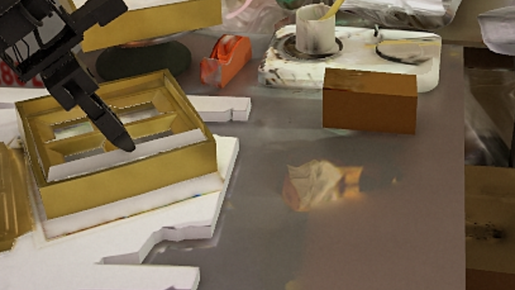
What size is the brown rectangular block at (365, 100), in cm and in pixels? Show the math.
Actual size ≈ 16.8 cm
Endpoints: (322, 97), (417, 105)
Apparent size = √((417 − 322)² + (105 − 97)²) = 95 px
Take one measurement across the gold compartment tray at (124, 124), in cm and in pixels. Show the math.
Actual size ≈ 24.6 cm
Endpoints: (35, 149), (189, 107)
Apparent size = √((189 − 35)² + (149 − 107)²) = 160 px
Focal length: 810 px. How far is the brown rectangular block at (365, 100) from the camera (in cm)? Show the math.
Depth = focal length × actual size / apparent size = 810 × 16.8 / 95 = 143.2 cm
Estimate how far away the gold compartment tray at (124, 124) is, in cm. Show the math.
Depth = focal length × actual size / apparent size = 810 × 24.6 / 160 = 124.5 cm
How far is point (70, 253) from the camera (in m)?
1.12
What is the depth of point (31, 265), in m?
1.10
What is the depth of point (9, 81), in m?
2.23
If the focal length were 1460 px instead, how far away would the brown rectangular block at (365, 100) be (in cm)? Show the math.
Depth = focal length × actual size / apparent size = 1460 × 16.8 / 95 = 258.2 cm
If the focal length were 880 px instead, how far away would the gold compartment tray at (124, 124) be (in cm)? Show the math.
Depth = focal length × actual size / apparent size = 880 × 24.6 / 160 = 135.3 cm
